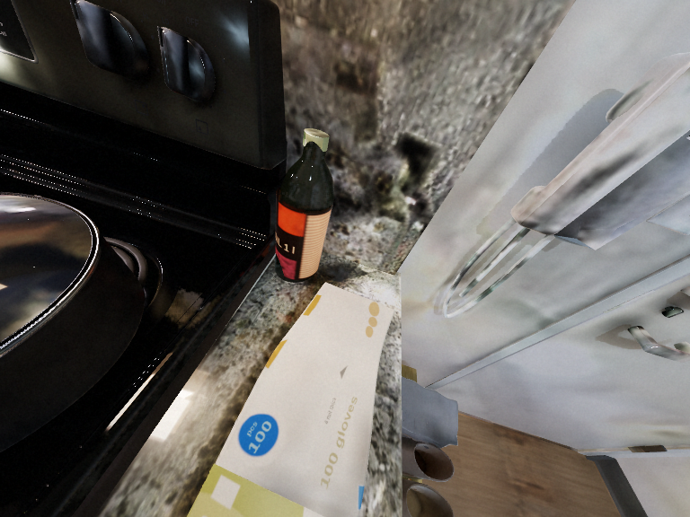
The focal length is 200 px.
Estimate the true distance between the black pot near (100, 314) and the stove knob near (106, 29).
~26.1 cm.
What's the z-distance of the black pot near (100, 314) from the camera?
~16.5 cm.
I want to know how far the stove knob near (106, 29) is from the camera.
~18.9 cm.
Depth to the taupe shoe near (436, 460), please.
~51.3 cm.
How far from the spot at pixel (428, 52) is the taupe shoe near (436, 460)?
~80.7 cm.
